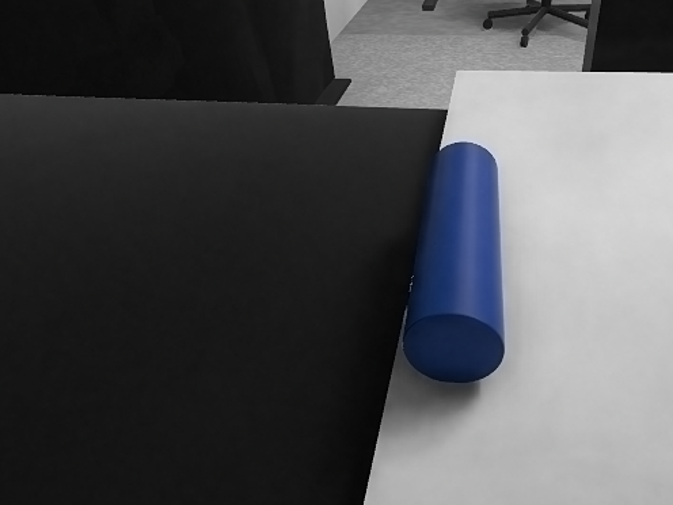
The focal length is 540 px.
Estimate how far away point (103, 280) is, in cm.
11.3
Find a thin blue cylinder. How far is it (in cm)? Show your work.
Position in the image: (452, 235)
Edges: (415, 262), (501, 262)
Size in the image = 501 − 415 = 86 px
True size ≈ 1.4 cm
Depth = focal length × true size / size in the image = 540 × 1.4 / 86 = 8.8 cm
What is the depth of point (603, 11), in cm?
40.5
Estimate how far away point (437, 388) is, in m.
0.081
